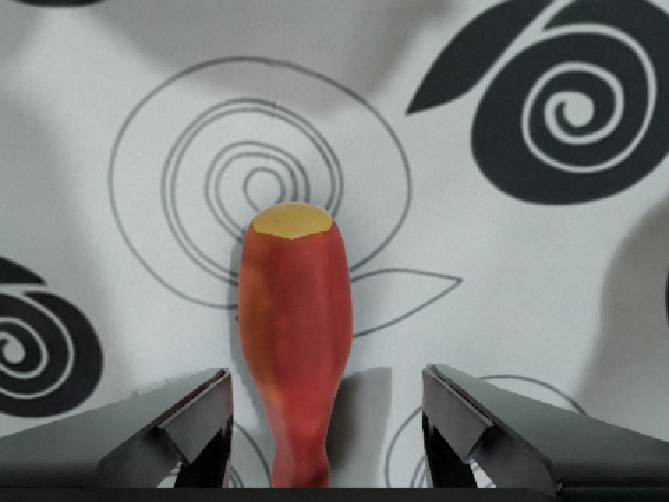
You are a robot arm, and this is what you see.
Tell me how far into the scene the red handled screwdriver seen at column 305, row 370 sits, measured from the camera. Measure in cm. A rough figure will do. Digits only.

16

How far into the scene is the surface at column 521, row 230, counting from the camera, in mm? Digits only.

174

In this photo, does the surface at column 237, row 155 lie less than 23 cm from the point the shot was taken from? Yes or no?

Yes.

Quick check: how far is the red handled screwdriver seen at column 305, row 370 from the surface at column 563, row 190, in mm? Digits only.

75

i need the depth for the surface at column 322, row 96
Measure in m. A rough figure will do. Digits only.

0.16

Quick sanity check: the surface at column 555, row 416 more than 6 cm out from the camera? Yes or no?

Yes.

